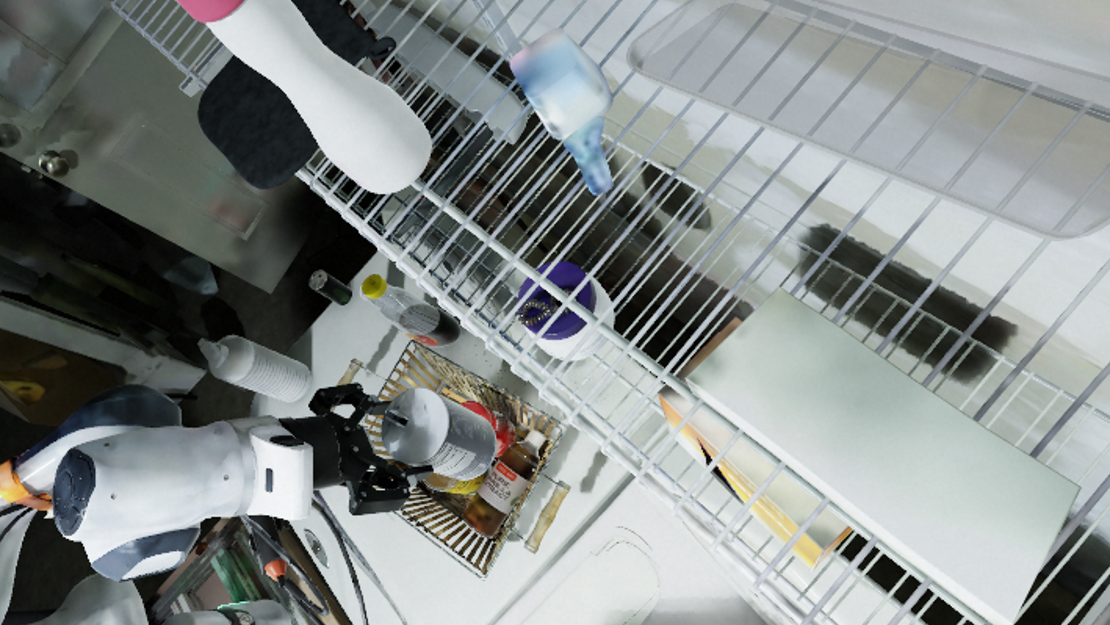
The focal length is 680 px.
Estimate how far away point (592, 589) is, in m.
1.002
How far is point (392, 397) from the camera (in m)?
1.277
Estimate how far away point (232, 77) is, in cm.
65.2
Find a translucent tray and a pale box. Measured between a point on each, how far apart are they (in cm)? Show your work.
Translucent tray: pixel (1023, 133), depth ≈ 34.7 cm
Pale box: pixel (996, 552), depth ≈ 27.2 cm
Gap across the image ≈ 19.8 cm
Depth gap = 34.7 - 27.2 = 7.5 cm
Straight-line distance = √(gap across the image² + depth gap²) = √(19.8² + 7.5²) = 21.2 cm
